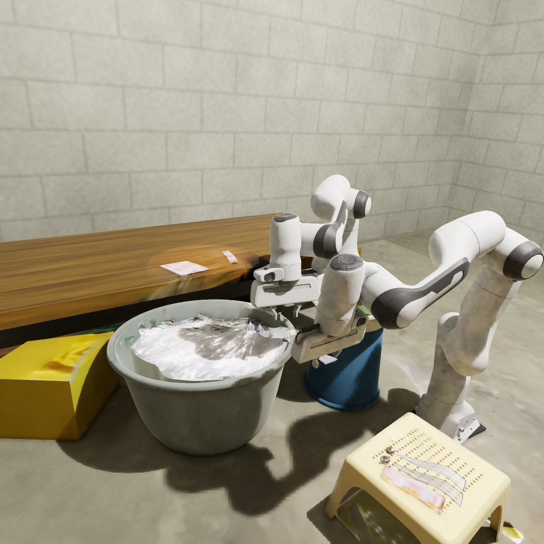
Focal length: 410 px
Using depth, how far is the spot at (206, 323) from the pink checked sheet at (185, 266)? Use a full sentence.
In the real scene, the spot at (206, 323) and the pink checked sheet at (185, 266) are separated by 1.0ft, point to point.

the depth at the transparent flared strip at (434, 480)? Use a full sentence.
The z-distance from the camera to the transparent flared strip at (434, 480) is 3.0ft.

Measure how much further back the spot at (291, 47) is relative to the spot at (222, 247). Use a full sentence.
Relative to the spot at (222, 247), the spot at (291, 47) is further back by 1.3ft.

Estimate how far the long pink packet at (413, 486) lies from the spot at (220, 131) in the physical scene. Use a full sentence.
The spot at (220, 131) and the long pink packet at (413, 486) are 6.4ft apart.

For the spot at (206, 323) and the long pink packet at (413, 486), whose distance to the camera is larger? Use a full sentence.
Between the long pink packet at (413, 486) and the spot at (206, 323), the one that lies farther from the camera is the spot at (206, 323).

